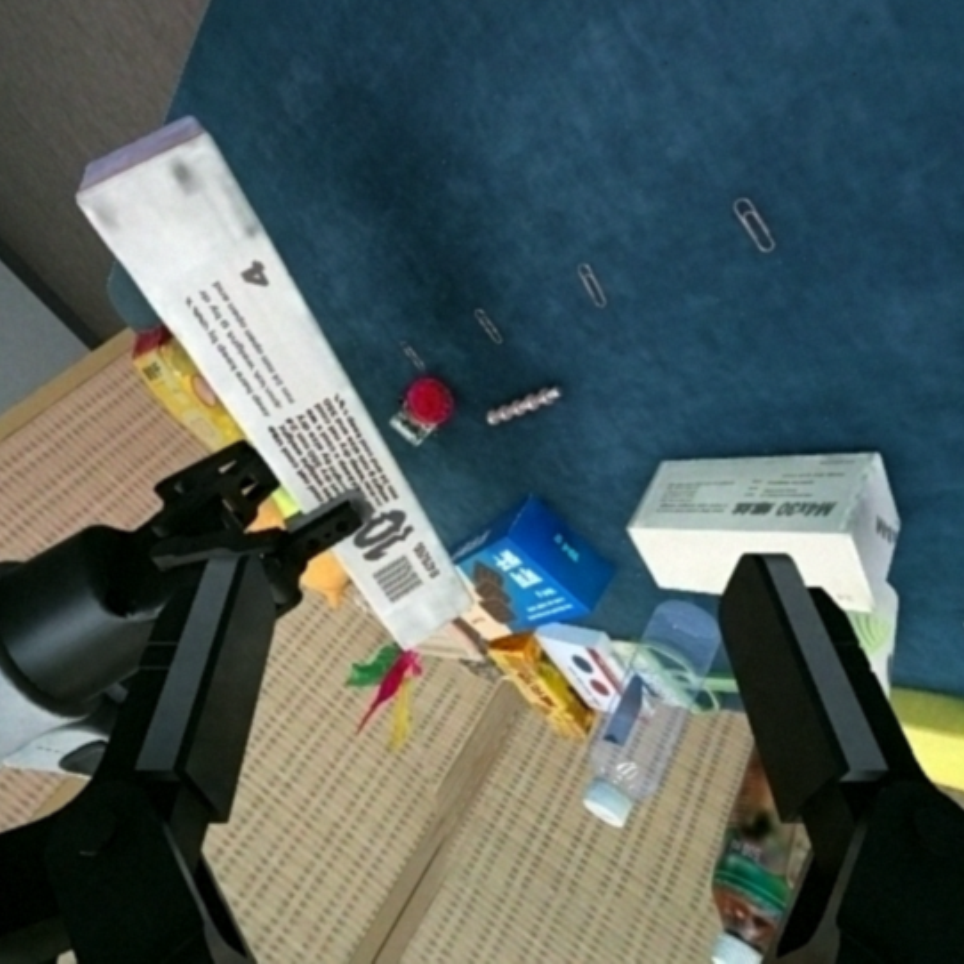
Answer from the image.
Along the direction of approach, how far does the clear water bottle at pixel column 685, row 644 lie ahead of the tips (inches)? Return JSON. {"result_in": 7.2}
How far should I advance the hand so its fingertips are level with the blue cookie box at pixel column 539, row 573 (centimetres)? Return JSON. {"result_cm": 24.1}
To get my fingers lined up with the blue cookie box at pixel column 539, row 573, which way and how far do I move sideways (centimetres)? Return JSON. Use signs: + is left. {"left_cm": -5.6}
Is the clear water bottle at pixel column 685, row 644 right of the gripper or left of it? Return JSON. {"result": "right"}
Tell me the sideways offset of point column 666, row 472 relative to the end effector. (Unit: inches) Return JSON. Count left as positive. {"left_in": -5.0}
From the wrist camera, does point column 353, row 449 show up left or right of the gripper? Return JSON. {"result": "left"}
